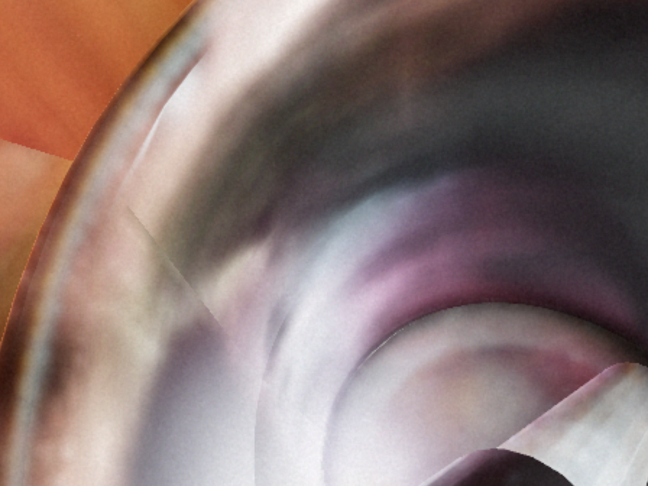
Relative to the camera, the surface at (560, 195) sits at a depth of 0.07 meters.
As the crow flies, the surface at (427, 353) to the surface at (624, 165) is 0.05 meters.
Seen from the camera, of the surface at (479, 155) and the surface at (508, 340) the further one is the surface at (508, 340).
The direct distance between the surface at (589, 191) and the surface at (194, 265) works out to 0.06 meters.
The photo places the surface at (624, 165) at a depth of 0.07 meters.
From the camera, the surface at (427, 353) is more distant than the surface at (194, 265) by 0.06 meters.
